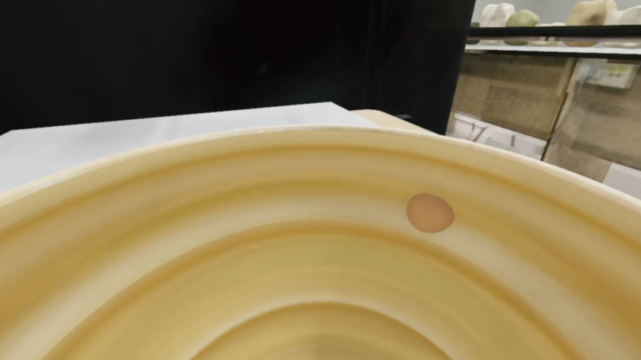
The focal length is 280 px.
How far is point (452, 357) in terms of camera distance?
0.257ft

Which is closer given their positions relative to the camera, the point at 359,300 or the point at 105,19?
the point at 359,300

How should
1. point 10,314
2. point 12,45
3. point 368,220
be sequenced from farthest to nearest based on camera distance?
point 12,45
point 368,220
point 10,314

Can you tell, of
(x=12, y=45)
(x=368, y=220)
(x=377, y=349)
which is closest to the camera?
(x=368, y=220)

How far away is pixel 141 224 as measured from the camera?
0.065 m

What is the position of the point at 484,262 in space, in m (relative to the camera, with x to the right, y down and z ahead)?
(0.038, 0.019, 0.064)

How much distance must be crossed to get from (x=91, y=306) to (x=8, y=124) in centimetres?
159.2

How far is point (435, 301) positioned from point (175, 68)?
4.516 ft

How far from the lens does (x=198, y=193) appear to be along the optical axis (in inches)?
2.80

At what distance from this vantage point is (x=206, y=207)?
2.97 inches

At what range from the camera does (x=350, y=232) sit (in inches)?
3.47

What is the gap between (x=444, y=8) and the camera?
1.250 meters

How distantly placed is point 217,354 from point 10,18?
1.501 m

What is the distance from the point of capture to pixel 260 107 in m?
1.375

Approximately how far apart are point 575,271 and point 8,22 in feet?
5.148

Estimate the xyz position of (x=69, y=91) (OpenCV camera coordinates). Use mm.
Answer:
(-986, -349, 1148)

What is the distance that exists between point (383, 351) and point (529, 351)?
5.6 centimetres

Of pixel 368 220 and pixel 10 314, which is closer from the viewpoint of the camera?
pixel 10 314

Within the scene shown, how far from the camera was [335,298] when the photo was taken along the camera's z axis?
97 mm

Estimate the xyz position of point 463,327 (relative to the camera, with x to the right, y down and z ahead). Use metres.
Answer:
(0.041, 0.042, 0.077)

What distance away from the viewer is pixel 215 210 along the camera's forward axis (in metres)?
0.077

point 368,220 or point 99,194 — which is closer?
point 99,194
